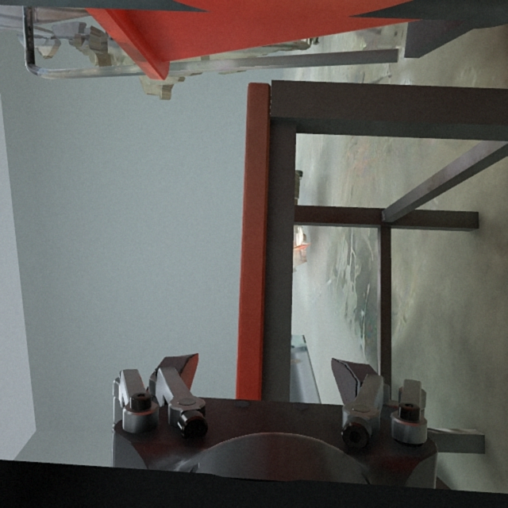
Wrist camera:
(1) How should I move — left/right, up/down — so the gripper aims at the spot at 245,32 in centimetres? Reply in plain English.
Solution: Aligning the claw with the spot at 245,32 in the end effector's frame takes 1.7 cm to the left and 29.9 cm up.
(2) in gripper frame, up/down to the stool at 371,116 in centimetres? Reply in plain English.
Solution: From the hand camera's perspective, the stool at 371,116 is offset from the gripper centerline by 14.9 cm up.
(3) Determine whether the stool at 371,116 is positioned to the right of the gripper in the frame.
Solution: yes
